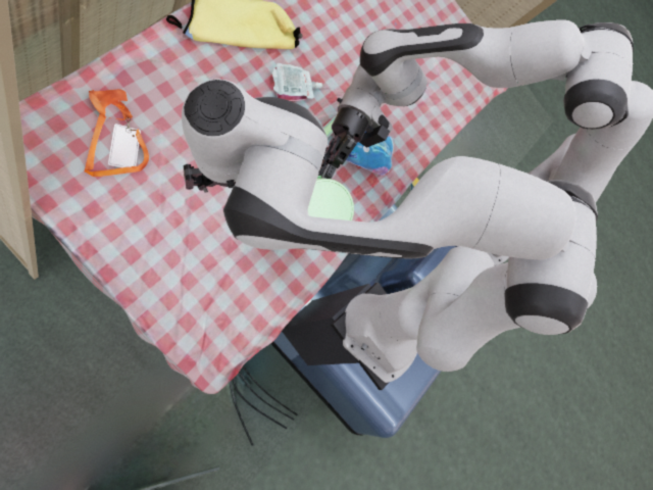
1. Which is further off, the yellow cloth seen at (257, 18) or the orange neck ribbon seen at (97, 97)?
the yellow cloth
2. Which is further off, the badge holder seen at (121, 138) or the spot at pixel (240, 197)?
the badge holder seen at (121, 138)
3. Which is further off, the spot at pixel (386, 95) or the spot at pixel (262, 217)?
the spot at pixel (386, 95)
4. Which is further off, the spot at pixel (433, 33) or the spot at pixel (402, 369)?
the spot at pixel (402, 369)
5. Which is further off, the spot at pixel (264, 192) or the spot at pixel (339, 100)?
the spot at pixel (339, 100)
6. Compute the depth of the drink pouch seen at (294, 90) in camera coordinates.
approximately 137.4 cm
